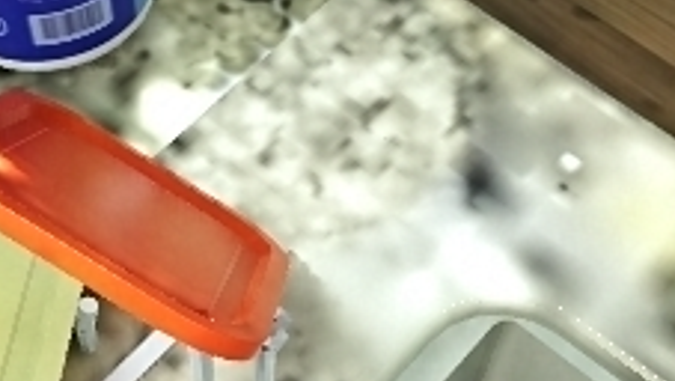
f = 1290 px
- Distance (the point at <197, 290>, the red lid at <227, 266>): 2in
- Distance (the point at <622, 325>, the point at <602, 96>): 5in
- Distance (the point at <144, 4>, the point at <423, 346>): 8in
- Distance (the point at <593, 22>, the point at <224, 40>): 48in
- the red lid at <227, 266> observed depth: 19in
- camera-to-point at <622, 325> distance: 21in
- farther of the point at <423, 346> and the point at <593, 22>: the point at <593, 22>
